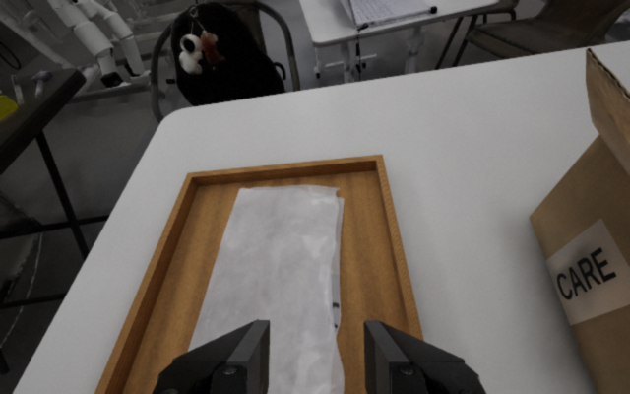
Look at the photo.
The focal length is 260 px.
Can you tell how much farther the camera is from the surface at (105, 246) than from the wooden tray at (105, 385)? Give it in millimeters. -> 108
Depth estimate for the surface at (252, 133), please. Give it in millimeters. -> 380
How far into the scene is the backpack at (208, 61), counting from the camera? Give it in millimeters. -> 883
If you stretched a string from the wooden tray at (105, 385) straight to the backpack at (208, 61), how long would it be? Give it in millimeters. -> 949
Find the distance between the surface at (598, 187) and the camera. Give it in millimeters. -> 165
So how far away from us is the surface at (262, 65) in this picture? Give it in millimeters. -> 952
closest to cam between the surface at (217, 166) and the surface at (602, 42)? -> surface at (217, 166)
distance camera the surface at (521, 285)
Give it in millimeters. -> 206
